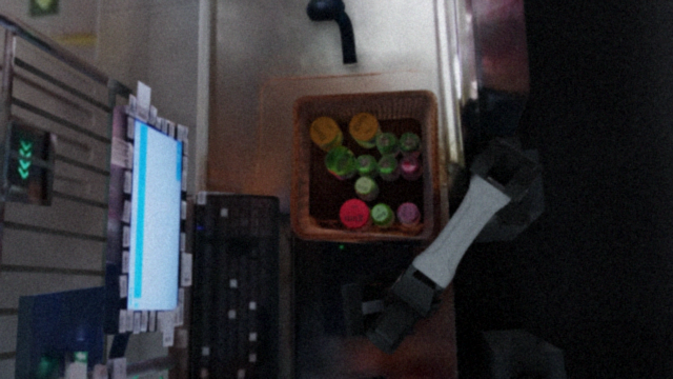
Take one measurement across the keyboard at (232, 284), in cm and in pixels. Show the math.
Real span ~ 16.5 cm
Opposite edges: (194, 284), (279, 286)
Span in pixels = sqrt((279 - 194)**2 + (286 - 284)**2) = 85 px
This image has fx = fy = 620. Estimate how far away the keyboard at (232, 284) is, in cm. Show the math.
Distance from the camera = focal length * real span / span in pixels = 620 * 16.5 / 85 = 120.4 cm
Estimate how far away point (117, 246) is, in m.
0.910
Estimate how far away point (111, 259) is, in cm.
90.8
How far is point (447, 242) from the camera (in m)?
0.985
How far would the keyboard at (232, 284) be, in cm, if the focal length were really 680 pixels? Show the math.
Distance from the camera = focal length * real span / span in pixels = 680 * 16.5 / 85 = 132.0 cm
